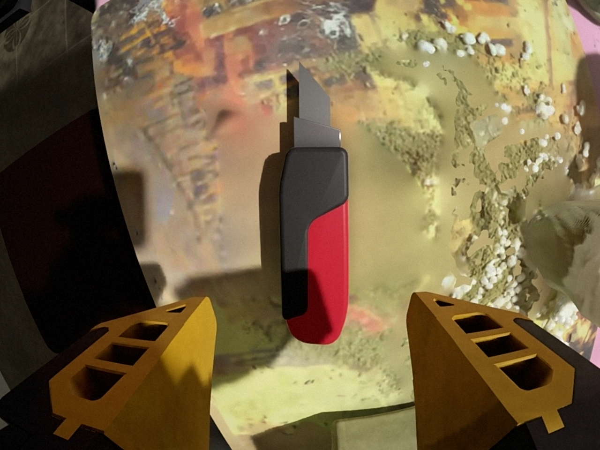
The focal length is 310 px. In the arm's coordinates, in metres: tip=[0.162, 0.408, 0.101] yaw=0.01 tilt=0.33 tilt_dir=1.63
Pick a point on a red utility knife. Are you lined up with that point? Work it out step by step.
Red utility knife: at (306, 245)
Going straight down, the gripper lands at: (312, 260)
Offset right in the picture ≈ -0.003 m
Offset up in the picture ≈ 0.007 m
Picture right, in the arm's axes = (cos(yaw), sin(yaw)) = (cos(0.01), sin(0.01)) = (1.000, 0.010)
Picture up, in the arm's axes = (-sin(yaw), cos(yaw)) = (-0.010, 1.000)
Move = offset right × picture right + offset up × picture up = -0.003 × (1.000, 0.010) + 0.007 × (-0.010, 1.000) = (-0.003, 0.007) m
New position = tip + move = (0.162, 0.408) + (-0.003, 0.007) = (0.159, 0.415) m
Length of the move = √((-0.003)² + 0.007²) = 0.008 m
Lined up (within 0.02 m)? 0.008 < 0.02, so yes
